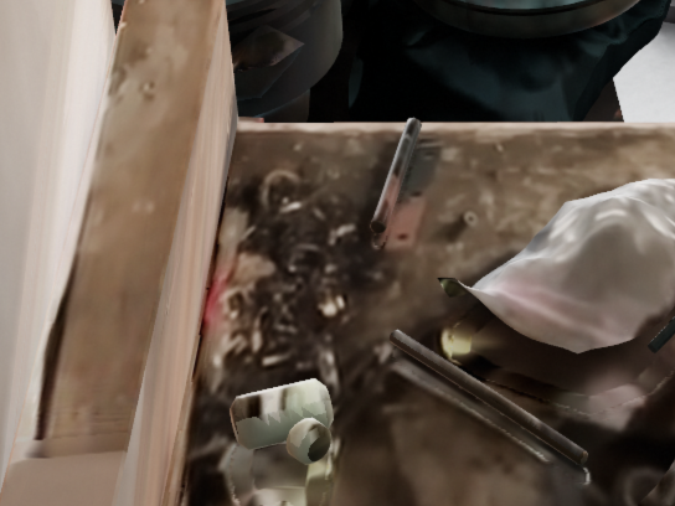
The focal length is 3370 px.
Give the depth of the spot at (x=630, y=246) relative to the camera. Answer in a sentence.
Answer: Seen from the camera, the spot at (x=630, y=246) lies at a depth of 113.4 cm.
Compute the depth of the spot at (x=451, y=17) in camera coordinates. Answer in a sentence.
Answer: The depth of the spot at (x=451, y=17) is 148.8 cm.
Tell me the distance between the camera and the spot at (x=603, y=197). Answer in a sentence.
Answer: Measured from the camera, the spot at (x=603, y=197) is 115.8 cm away.
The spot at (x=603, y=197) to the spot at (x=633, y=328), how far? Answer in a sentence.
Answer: distance from the spot at (x=603, y=197) to the spot at (x=633, y=328) is roughly 6.7 cm
